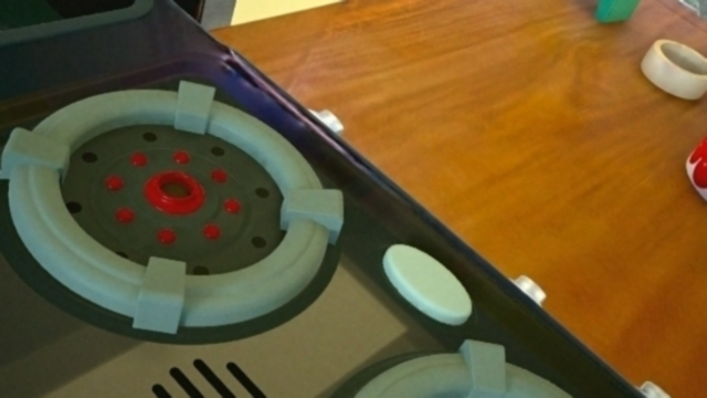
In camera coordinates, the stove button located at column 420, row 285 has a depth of 0.207 m.
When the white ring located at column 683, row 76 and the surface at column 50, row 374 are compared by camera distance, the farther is the white ring located at column 683, row 76.
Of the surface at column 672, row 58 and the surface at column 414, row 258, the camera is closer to the surface at column 414, row 258.
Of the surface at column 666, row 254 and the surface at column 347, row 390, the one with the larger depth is the surface at column 666, row 254.
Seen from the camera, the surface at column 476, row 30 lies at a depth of 0.434 m.
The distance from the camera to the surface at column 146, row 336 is 0.174 m.
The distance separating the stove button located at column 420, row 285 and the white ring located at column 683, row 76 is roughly 0.305 m.
